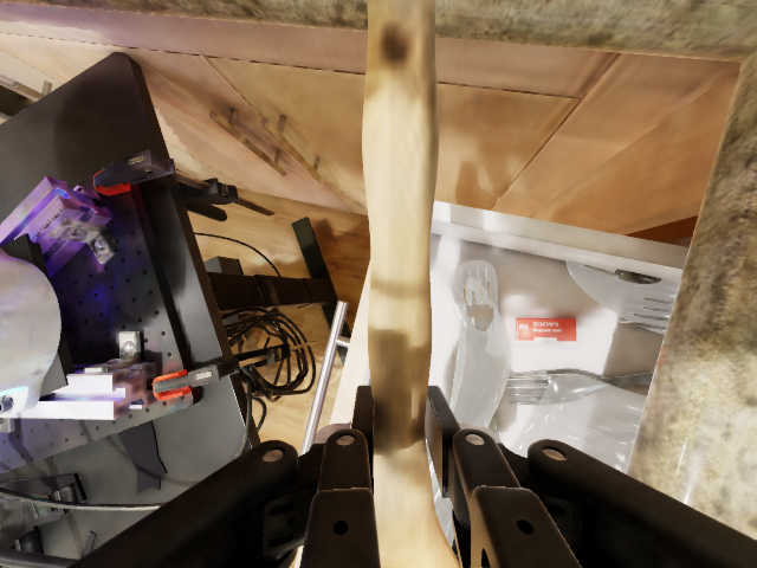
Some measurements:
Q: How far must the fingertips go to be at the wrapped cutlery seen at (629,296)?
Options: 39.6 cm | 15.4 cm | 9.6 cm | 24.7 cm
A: 24.7 cm
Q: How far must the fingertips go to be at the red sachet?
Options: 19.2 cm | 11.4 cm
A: 19.2 cm
